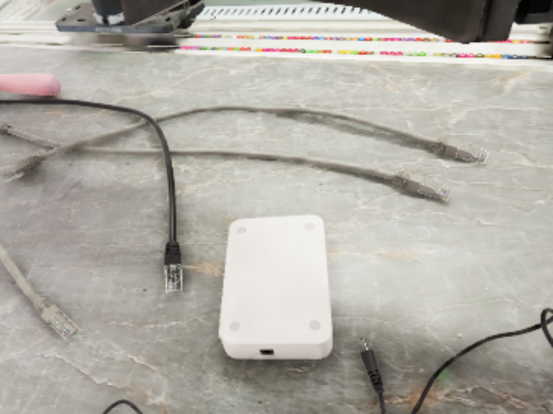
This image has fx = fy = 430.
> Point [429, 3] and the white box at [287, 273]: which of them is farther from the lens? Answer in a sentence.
I'd go with the white box at [287, 273].
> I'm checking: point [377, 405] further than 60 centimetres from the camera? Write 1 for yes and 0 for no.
0
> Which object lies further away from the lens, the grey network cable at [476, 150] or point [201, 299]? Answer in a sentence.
The more distant is the grey network cable at [476, 150].
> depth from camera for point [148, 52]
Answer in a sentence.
It's 58.2 centimetres away.
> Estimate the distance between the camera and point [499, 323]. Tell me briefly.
Estimated at 27.2 centimetres.
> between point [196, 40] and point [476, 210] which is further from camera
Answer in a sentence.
Point [196, 40] is deeper.
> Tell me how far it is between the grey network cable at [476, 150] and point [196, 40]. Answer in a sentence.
My estimate is 39.0 centimetres.
